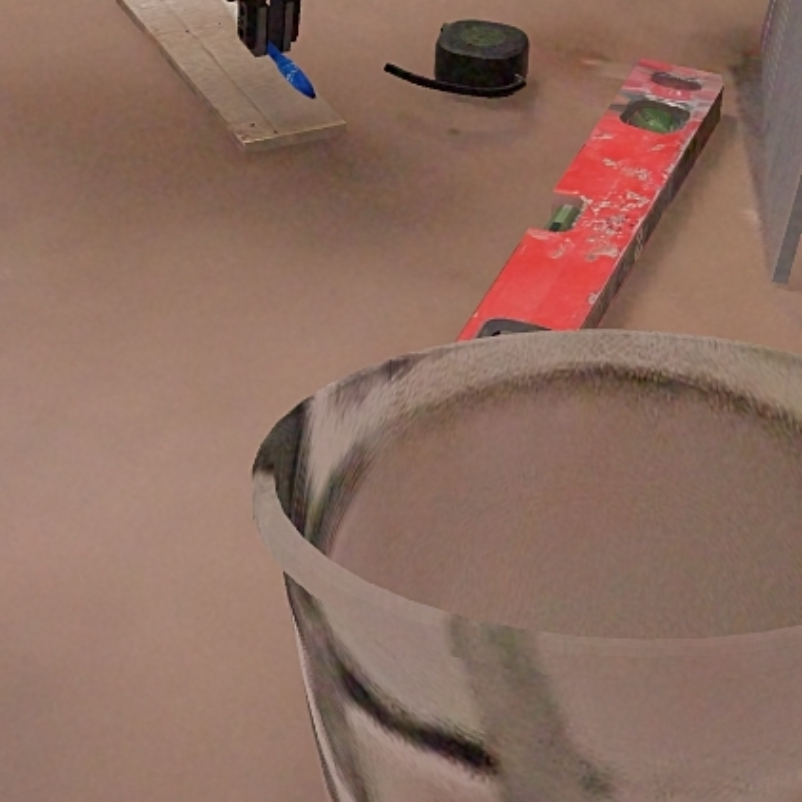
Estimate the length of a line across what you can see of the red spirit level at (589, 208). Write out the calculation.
Real span ≈ 6.5 cm
Edges: (555, 186), (646, 245)
Span in the image = √((646 - 555)² + (245 - 186)²) = 108 px
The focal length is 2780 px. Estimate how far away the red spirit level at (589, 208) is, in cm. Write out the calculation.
Distance = focal length × real span / span in the image = 2780 × 6.5 / 108 = 167.3 cm
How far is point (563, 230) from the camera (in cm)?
165.3
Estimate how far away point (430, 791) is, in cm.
105.7
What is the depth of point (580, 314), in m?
1.559
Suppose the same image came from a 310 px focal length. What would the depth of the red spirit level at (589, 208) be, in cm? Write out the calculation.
Distance = focal length × real span / span in the image = 310 × 6.5 / 108 = 18.7 cm
